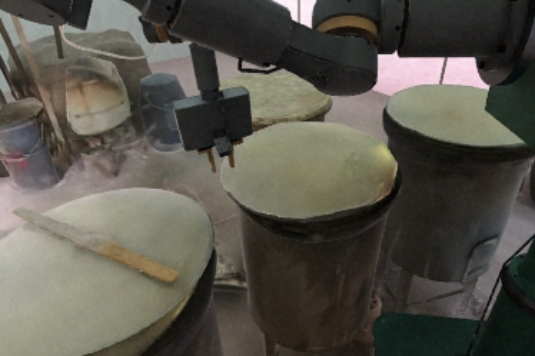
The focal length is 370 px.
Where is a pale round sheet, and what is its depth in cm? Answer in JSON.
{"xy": [283, 155], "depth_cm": 86.1}
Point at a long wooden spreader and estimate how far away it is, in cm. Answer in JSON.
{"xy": [108, 250], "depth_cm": 60.2}
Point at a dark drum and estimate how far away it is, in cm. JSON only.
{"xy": [296, 286], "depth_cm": 82.6}
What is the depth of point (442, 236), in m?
1.049
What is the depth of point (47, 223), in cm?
67.9
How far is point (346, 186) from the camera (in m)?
0.754
